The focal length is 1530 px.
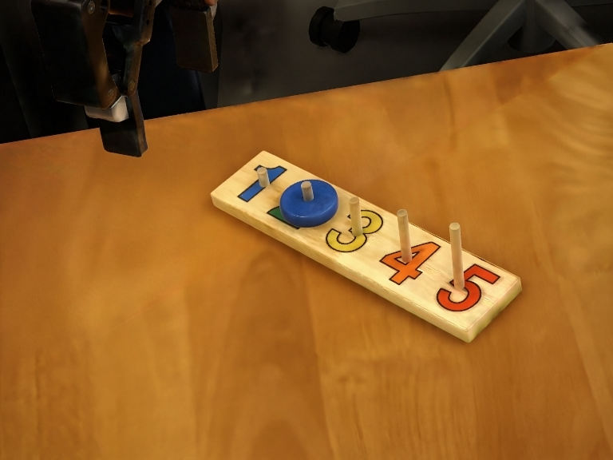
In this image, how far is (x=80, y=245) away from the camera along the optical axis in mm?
1018

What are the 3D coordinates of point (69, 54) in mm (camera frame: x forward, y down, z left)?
(684, -78, 106)

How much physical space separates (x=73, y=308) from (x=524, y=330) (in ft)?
0.938

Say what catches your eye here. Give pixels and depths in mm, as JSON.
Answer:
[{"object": "blue ring", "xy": [302, 213], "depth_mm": 980}, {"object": "wooden peg board", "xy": [342, 244], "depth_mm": 969}]

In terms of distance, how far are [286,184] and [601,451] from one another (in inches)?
11.50

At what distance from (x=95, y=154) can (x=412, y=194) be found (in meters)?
0.234

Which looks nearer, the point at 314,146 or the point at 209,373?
the point at 209,373

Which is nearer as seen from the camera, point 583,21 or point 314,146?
point 314,146

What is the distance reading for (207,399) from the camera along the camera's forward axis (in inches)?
35.64

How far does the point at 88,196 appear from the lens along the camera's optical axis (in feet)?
3.455

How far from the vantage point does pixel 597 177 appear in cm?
100.2

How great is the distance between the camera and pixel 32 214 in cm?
104.7

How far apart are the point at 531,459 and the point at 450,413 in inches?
2.21

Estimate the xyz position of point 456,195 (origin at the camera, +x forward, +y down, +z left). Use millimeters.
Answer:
(1007, -23, -99)

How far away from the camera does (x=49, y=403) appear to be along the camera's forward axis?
36.18 inches

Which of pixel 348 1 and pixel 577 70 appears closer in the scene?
pixel 577 70

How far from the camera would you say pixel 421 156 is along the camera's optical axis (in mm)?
1039

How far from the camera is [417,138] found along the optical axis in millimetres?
1053
